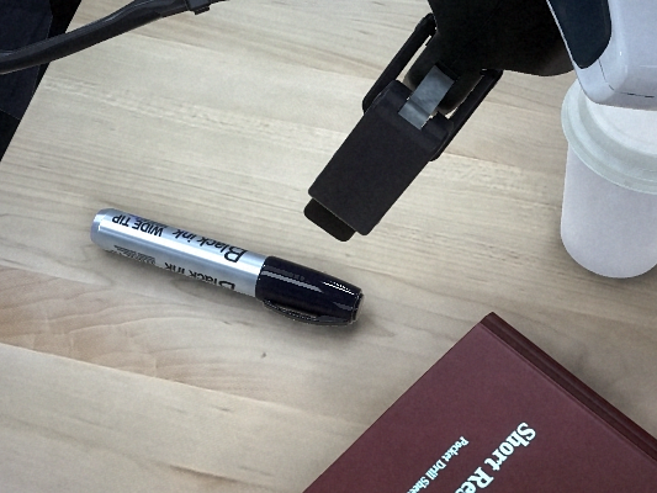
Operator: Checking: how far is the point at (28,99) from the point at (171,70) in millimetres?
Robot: 1204
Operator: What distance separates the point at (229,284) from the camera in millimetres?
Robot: 635
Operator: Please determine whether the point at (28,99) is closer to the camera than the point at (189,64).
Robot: No
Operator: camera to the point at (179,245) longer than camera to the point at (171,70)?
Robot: No
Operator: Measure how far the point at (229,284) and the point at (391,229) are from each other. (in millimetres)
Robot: 93
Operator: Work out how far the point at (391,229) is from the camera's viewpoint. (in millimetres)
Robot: 673
